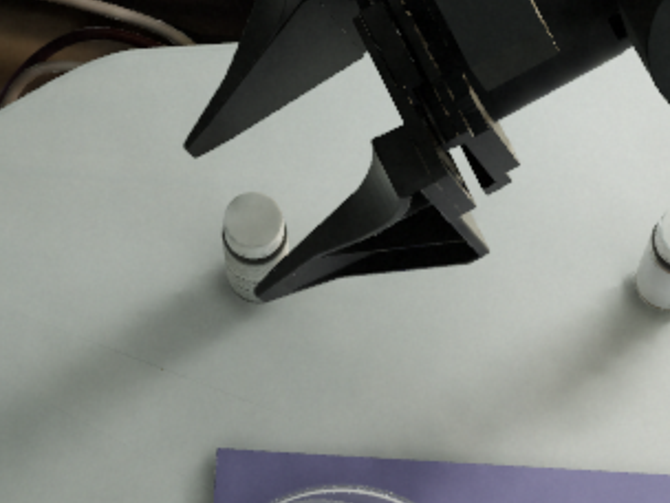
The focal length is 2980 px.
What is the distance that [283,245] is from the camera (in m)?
1.078

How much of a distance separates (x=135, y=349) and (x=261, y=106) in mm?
139

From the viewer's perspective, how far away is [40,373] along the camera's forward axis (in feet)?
3.705

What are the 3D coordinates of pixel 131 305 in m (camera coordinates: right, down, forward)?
(-0.077, 0.021, 1.136)

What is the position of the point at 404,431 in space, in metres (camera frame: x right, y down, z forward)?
(0.026, 0.068, 1.123)

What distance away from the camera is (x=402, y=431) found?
1123 mm

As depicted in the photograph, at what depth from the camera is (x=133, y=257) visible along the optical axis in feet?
3.742

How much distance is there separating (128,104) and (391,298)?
127 mm

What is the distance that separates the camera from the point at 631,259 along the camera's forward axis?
1.140 metres

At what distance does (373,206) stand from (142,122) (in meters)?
0.216

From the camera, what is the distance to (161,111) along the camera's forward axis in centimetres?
115.5

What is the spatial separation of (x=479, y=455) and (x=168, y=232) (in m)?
0.146

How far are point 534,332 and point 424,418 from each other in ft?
0.176

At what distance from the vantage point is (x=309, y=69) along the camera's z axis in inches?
40.49

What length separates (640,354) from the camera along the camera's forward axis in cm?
113.0

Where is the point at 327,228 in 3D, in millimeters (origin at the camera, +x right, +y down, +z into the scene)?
(-3, -8, 984)

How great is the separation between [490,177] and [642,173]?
0.158m

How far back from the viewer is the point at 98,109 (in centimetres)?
115.6
